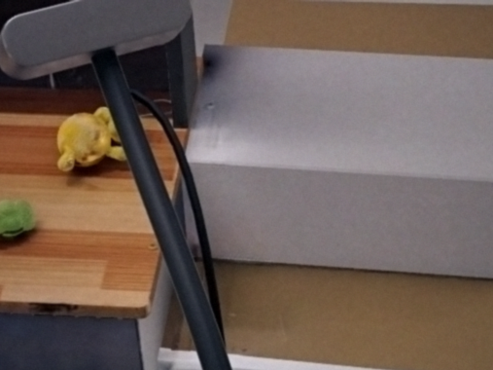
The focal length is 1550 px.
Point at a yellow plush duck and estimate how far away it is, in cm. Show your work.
Location: (88, 129)
Edge pixels: (83, 113), (92, 164)
Size in pixels = √((92 - 83)² + (164 - 113)²) = 52 px
True size ≈ 3.9 cm
Distance from the camera = focal length · true size / size in pixels = 1550 · 3.9 / 52 = 116.2 cm
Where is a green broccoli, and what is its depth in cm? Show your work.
Location: (9, 217)
Edge pixels: (7, 200), (7, 238)
Size in pixels = 238 - 200 = 38 px
True size ≈ 2.8 cm
Distance from the camera = focal length · true size / size in pixels = 1550 · 2.8 / 38 = 114.2 cm
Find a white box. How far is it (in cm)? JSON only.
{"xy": [299, 182], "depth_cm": 121.4}
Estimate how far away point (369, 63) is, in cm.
130.3
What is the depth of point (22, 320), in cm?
111.6
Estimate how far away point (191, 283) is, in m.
0.66
